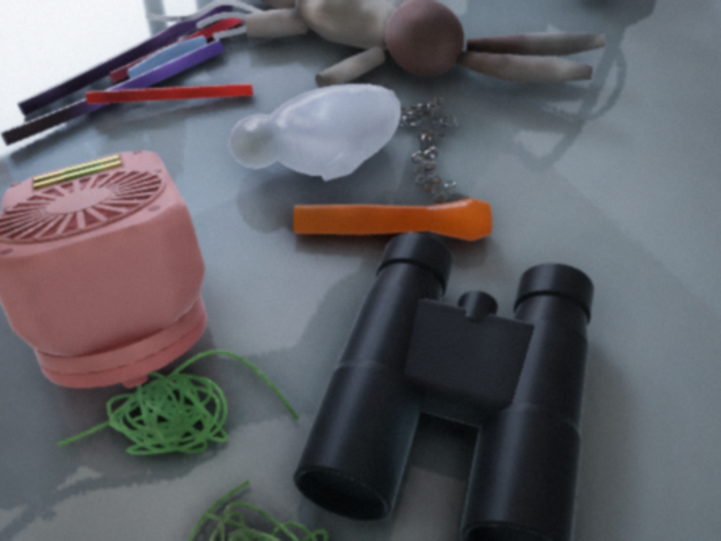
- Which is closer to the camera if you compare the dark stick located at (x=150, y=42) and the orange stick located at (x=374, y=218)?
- The orange stick is nearer the lens.
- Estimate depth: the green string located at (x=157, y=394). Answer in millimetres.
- Its depth is about 342 millimeters.
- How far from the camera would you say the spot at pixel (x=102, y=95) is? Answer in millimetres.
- Close to 454 millimeters.
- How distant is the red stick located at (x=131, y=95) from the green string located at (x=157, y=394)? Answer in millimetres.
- I get 190 millimeters.
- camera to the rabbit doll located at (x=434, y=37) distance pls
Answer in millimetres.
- It's about 458 millimeters away.
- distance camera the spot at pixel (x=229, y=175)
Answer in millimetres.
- That's 437 millimeters.
